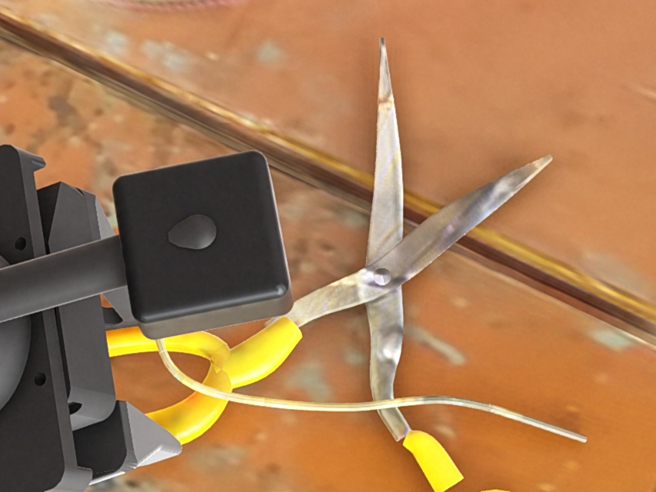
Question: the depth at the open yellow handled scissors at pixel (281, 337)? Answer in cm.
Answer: 70.4 cm

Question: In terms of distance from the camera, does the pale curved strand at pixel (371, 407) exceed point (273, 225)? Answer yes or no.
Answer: yes

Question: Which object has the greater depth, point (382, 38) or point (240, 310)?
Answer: point (382, 38)

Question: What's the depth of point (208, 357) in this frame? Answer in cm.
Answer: 70.6 cm

